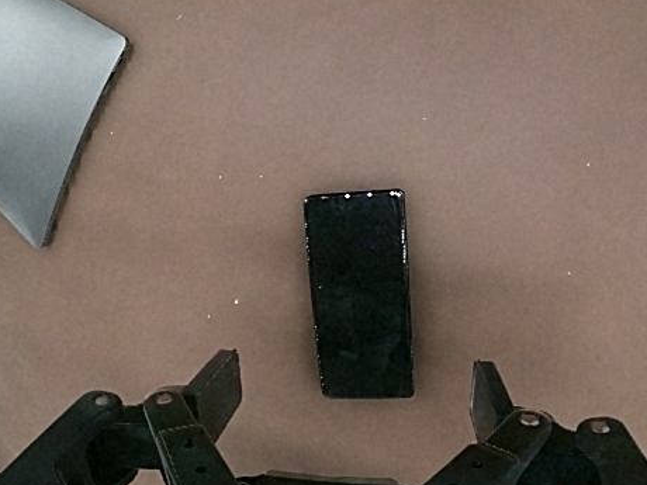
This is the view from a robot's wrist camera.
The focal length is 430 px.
1. how far left-right is the laptop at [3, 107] relative to the hand
left 14.4 in
2. Looking at the image, is the black phone situated on the gripper's left or right?
left
3. What's the remaining forward stroke to the black phone?
5.6 in
4. Along the gripper's forward direction, how far do the fingertips have left to the laptop?
5.7 in
5. The gripper tips — how far from the surface at [522, 180]?
7.9 in
6. For the hand to aim right at the laptop, up or down according to its camera?
up
